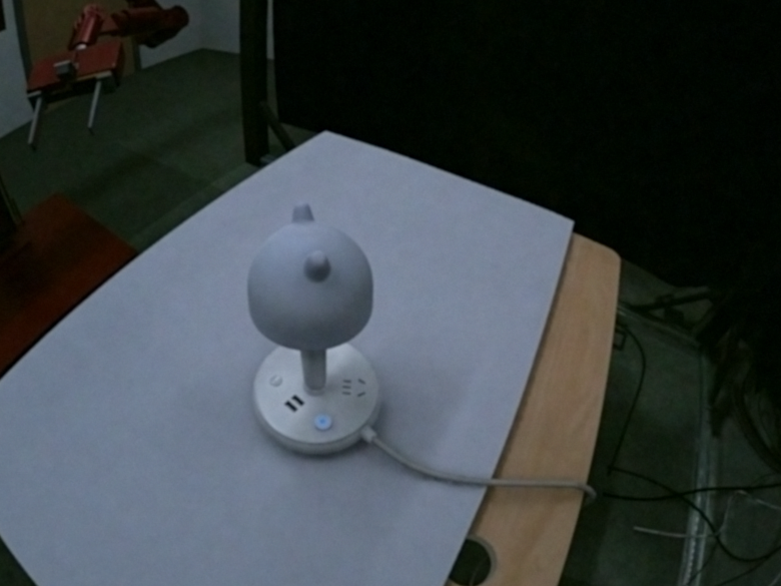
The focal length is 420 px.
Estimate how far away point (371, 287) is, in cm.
27.8
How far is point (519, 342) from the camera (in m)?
0.477
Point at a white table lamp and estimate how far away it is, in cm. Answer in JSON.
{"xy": [319, 265], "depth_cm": 23.2}
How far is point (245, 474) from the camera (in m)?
0.320
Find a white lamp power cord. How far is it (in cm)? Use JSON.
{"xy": [416, 468], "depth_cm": 34.0}
